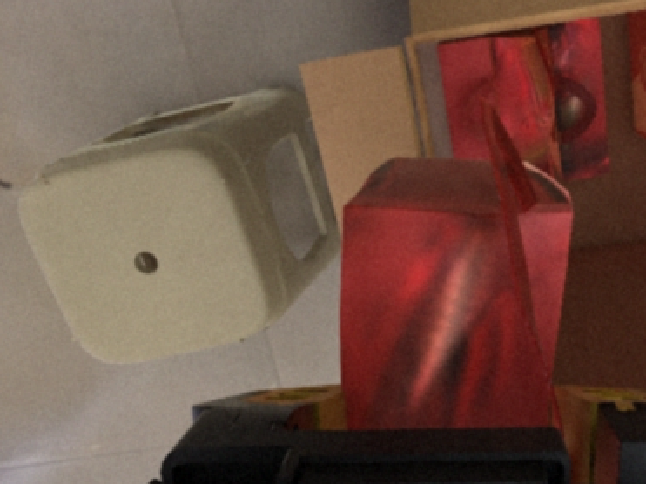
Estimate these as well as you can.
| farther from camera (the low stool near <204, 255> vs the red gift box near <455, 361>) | low stool |
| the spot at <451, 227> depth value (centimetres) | 14.9 |
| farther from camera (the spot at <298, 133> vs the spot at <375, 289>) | spot at <298, 133> |
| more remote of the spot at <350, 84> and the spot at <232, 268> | spot at <232, 268> |
